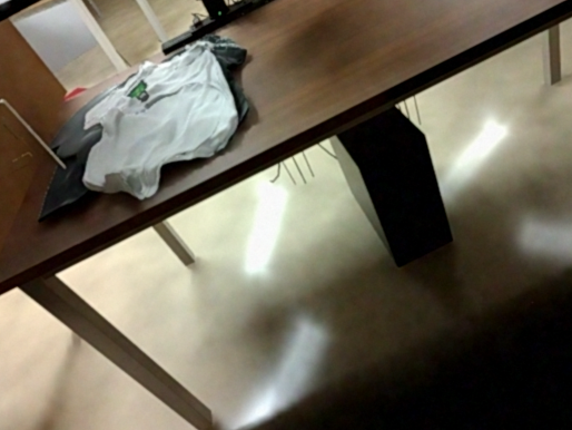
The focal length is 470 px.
Operator: Could you tell me how far apart pixel (501, 64) and pixel (490, 354) really are in metres? Round it. Format: JSON
Robot: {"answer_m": 1.34}
Operator: Which is further into the scene, pixel (297, 17) or pixel (393, 8)? Format: JSON
Robot: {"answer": "pixel (297, 17)"}
Operator: Camera distance of pixel (490, 354) in metres? Round it. Format: JSON
Robot: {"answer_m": 1.16}
